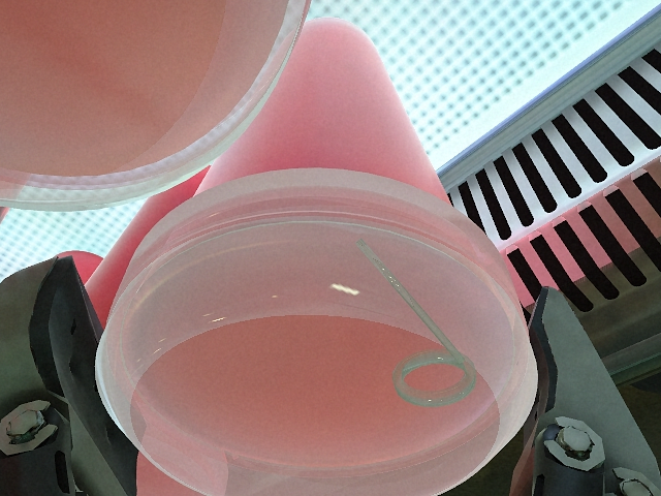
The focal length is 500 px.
How far away does pixel [646, 236] sit from the point where this was shot?
[a] 13.3 centimetres [b] 20.6 centimetres [c] 8.6 centimetres
-> [b] 20.6 centimetres
How far away does pixel [68, 393] sit from the point where this was shot?
[a] 8.9 centimetres [b] 16.8 centimetres
-> [a] 8.9 centimetres
How far away does pixel [546, 404] sit from the point where this was shot?
[a] 19.4 centimetres [b] 9.2 centimetres
-> [b] 9.2 centimetres
How far away does pixel [360, 36] sit from the point where this was shot?
[a] 21.8 centimetres [b] 40.3 centimetres
-> [a] 21.8 centimetres
How far away does pixel [283, 124] sit from the point where this was shot?
[a] 2.9 centimetres [b] 6.0 centimetres [c] 26.0 centimetres [d] 12.5 centimetres
-> [d] 12.5 centimetres
How far away does pixel [90, 448] sit from the point where this was shot?
[a] 5.9 centimetres [b] 8.9 centimetres
-> [b] 8.9 centimetres
depth from camera for pixel [77, 291]
[a] 13.8 centimetres [b] 9.7 centimetres
-> [b] 9.7 centimetres
